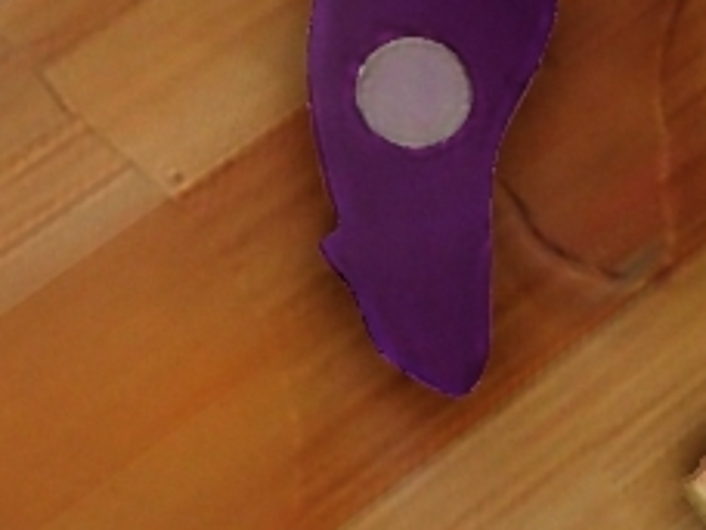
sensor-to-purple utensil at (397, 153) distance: 21.0 centimeters
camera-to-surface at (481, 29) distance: 21.6 centimeters
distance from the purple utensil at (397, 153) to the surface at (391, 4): 2.6 centimeters
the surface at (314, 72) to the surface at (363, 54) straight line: 0.9 centimeters
